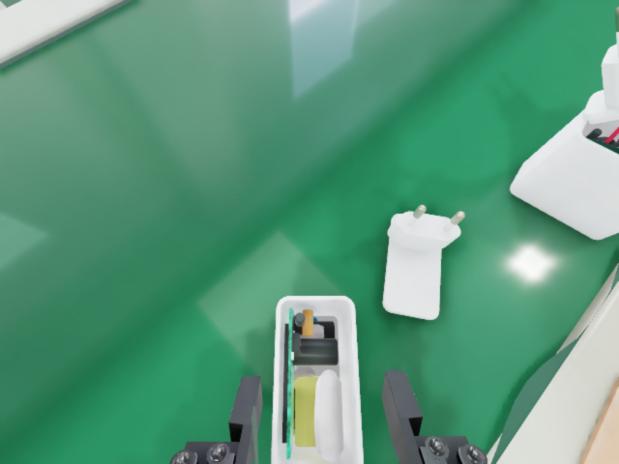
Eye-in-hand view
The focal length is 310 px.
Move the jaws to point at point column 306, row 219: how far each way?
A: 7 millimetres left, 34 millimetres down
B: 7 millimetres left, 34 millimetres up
B
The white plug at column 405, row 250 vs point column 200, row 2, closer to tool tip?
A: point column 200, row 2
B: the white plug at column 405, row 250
B
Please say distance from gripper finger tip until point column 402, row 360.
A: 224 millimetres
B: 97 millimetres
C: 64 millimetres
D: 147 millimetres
C
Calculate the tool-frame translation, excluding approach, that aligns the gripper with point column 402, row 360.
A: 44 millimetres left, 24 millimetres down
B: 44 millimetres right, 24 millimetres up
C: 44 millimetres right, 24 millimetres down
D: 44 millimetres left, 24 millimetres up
C
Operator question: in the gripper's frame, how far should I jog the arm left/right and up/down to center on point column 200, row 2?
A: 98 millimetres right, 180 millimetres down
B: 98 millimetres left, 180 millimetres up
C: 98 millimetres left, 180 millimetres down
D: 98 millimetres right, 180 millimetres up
B
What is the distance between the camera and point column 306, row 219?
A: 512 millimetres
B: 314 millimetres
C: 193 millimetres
C
